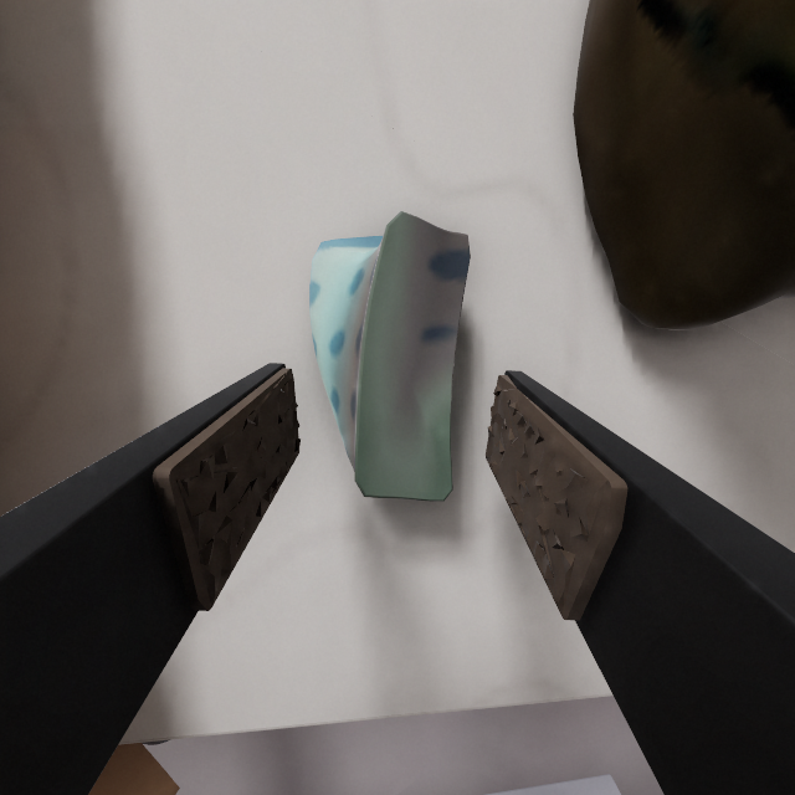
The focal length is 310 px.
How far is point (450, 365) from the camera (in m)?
0.090
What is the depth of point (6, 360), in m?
0.120
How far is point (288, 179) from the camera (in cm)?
11.4
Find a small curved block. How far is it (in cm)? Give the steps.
Pixel: (381, 380)
Edge pixels: (373, 497), (394, 217)
Apparent size = √((394 − 373)² + (497 − 217)²) = 281 px
Physical size ≈ 8.0 cm
Depth = focal length × physical size / apparent size = 310 × 8.0 / 281 = 8.8 cm
